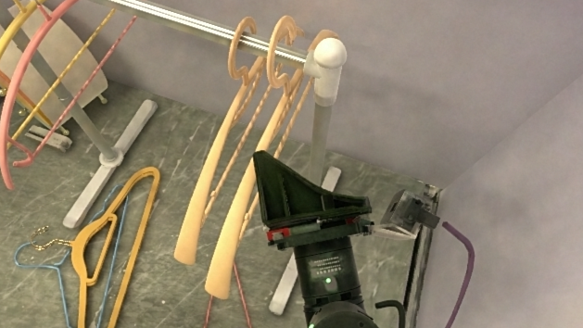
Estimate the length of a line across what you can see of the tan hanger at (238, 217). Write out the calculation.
True size ≈ 15.0 cm
Edge pixels: (214, 296), (254, 169)
Apparent size = sqrt((254 - 214)^2 + (296 - 169)^2) = 133 px
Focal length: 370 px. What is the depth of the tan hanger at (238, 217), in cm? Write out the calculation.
Depth = focal length * true size / apparent size = 370 * 15.0 / 133 = 41.7 cm
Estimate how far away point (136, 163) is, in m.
0.925
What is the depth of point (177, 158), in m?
0.936
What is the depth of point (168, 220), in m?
0.869
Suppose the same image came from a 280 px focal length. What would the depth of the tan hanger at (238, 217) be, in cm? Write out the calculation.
Depth = focal length * true size / apparent size = 280 * 15.0 / 133 = 31.6 cm
